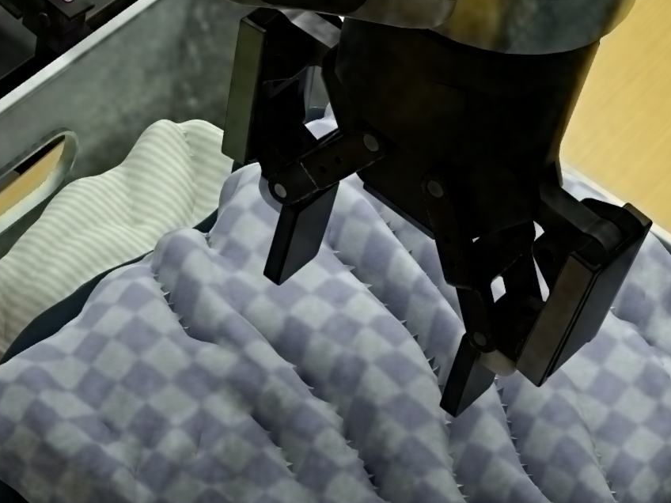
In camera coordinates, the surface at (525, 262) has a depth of 0.950 m.
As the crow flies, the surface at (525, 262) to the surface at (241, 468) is 0.133 m.
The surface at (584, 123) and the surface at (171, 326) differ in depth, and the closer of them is the surface at (171, 326).
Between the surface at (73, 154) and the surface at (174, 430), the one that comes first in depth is the surface at (174, 430).
